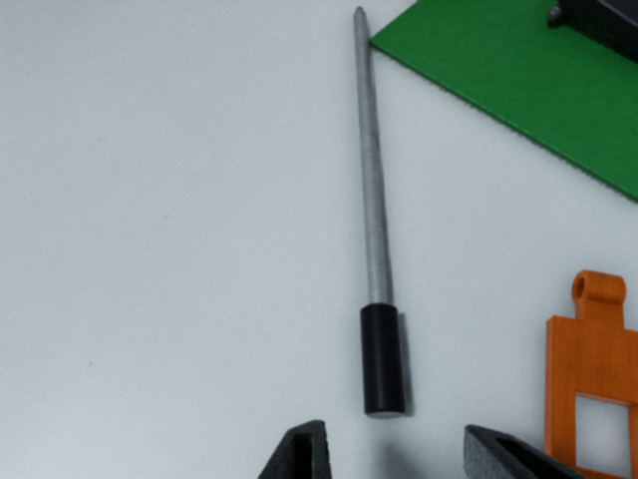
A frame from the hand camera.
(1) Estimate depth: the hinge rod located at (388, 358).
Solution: It's about 14.1 centimeters away.
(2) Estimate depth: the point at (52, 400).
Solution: It's about 14.8 centimeters away.
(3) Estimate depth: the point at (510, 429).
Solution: It's about 14.3 centimeters away.
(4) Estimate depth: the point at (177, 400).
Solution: It's about 14.8 centimeters away.
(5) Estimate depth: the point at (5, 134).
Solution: It's about 19.9 centimeters away.
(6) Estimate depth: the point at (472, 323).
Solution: It's about 15.9 centimeters away.
